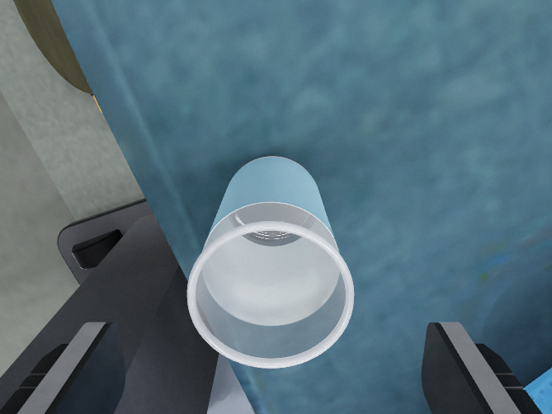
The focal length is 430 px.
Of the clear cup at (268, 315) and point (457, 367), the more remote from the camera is the clear cup at (268, 315).
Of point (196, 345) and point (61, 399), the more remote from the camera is point (196, 345).
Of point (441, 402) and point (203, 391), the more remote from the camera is point (203, 391).
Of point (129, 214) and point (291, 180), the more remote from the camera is point (129, 214).
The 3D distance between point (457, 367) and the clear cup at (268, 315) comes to 9 cm.
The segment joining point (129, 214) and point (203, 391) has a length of 56 cm.
